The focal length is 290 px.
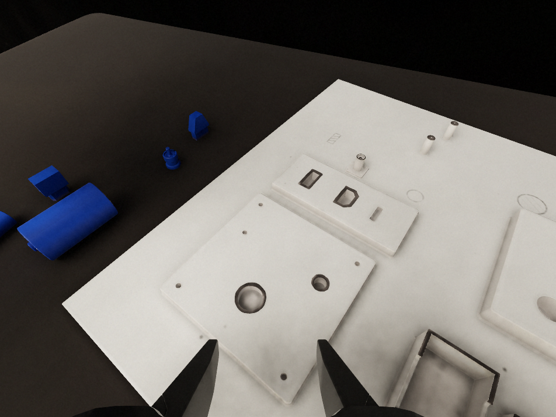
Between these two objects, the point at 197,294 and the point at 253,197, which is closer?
the point at 197,294

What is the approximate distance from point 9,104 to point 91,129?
5.23 inches

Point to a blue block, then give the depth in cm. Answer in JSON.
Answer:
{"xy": [195, 124], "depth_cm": 29.9}

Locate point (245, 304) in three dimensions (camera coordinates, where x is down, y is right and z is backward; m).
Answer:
(0.066, -0.022, -0.197)

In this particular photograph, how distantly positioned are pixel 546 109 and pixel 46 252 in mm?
542

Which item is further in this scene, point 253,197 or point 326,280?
point 253,197

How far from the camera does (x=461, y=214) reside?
0.815 feet

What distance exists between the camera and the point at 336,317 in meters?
0.185

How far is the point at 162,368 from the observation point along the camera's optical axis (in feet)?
0.565

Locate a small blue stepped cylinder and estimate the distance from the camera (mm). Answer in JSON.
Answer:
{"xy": [170, 154], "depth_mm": 278}

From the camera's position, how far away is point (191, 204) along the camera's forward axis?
0.825 feet

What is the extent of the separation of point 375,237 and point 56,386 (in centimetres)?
23.3

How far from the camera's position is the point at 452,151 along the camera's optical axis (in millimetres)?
299

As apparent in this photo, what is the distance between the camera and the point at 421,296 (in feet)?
0.666

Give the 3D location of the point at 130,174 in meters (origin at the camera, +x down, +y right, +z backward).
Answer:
(-0.033, -0.146, -0.282)

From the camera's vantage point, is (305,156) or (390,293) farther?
(305,156)

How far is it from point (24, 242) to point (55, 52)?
367 millimetres

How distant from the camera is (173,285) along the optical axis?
19.6 cm

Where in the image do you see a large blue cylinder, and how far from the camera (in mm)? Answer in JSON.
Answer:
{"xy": [49, 235], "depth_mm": 205}

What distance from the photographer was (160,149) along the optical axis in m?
0.306
